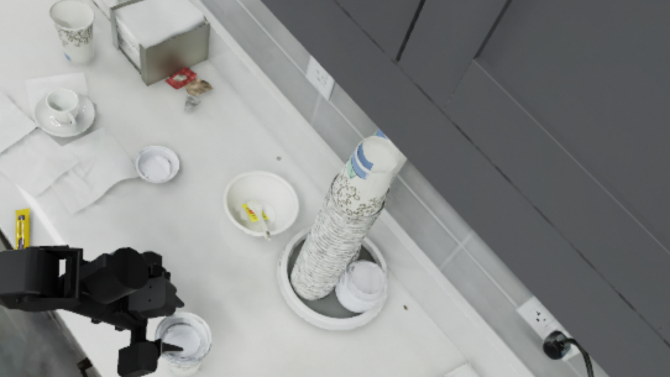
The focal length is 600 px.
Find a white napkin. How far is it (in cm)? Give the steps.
Location: (90, 150)
Edges: (53, 188), (122, 148)
Size in the image = sqrt((122 - 53)**2 + (188 - 148)**2) = 80 px
Real size ~ 16.3 cm
Distance from the camera = focal length * real size / size in the image = 600 * 16.3 / 80 = 122.2 cm
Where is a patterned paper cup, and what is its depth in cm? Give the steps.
Location: (78, 16)
Edges: (58, 38), (92, 24)
Size in the image = sqrt((92 - 58)**2 + (38 - 24)**2) = 37 px
Real size ~ 8.0 cm
Distance from the camera = focal length * real size / size in the image = 600 * 8.0 / 37 = 129.7 cm
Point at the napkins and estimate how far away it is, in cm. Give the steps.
Location: (160, 19)
Edges: (130, 31), (190, 2)
Size in the image = sqrt((190 - 130)**2 + (31 - 2)**2) = 67 px
Real size ~ 15.2 cm
Distance from the camera = focal length * real size / size in the image = 600 * 15.2 / 67 = 136.1 cm
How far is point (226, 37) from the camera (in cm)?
132.4
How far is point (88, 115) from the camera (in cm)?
127.8
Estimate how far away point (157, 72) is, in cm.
133.7
